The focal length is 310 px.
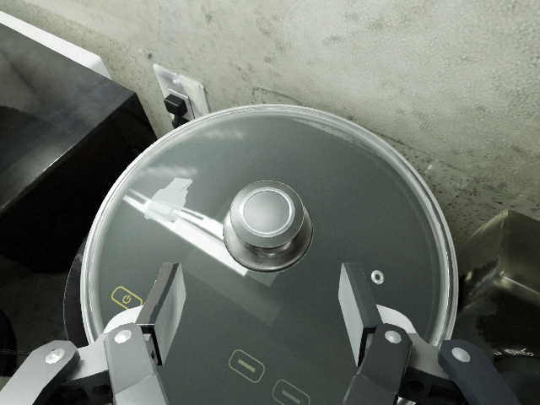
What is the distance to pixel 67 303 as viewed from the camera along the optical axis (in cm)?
21.9

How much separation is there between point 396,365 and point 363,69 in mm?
221

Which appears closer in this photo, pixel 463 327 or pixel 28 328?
pixel 463 327

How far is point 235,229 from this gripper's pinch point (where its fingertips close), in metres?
0.038

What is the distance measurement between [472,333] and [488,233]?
71mm

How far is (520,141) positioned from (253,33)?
0.747ft

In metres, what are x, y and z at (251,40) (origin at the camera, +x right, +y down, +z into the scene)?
(-0.017, -0.147, 0.283)

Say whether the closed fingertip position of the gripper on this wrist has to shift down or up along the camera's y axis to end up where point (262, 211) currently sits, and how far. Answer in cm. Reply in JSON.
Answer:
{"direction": "up", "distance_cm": 2.6}

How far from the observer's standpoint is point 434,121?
248 mm

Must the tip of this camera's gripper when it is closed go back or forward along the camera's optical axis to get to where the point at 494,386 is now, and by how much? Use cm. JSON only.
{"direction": "back", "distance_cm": 6.9}

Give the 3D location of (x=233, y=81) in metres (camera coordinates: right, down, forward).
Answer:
(-0.040, -0.132, 0.338)

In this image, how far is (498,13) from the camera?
17.6 cm

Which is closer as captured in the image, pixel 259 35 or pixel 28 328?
pixel 259 35

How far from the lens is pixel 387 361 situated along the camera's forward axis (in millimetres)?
92

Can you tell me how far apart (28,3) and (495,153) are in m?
0.609

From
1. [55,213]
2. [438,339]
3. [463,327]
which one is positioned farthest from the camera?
[55,213]

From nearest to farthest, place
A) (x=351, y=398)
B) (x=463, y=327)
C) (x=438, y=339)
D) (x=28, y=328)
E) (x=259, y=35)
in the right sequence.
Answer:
(x=351, y=398), (x=438, y=339), (x=463, y=327), (x=259, y=35), (x=28, y=328)

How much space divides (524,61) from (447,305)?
0.157 metres

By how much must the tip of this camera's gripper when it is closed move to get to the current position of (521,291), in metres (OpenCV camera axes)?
(0.147, 0.019, 0.023)

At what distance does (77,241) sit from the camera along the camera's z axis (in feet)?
1.202

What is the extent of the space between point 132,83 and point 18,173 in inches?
9.02

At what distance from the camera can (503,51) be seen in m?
0.188

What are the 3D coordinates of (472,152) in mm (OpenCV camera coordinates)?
(164, -41, 250)

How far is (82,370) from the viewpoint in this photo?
0.315ft

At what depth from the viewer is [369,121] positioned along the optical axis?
0.281 meters

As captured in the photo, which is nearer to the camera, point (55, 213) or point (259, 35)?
point (259, 35)

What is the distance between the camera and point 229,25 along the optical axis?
283 mm
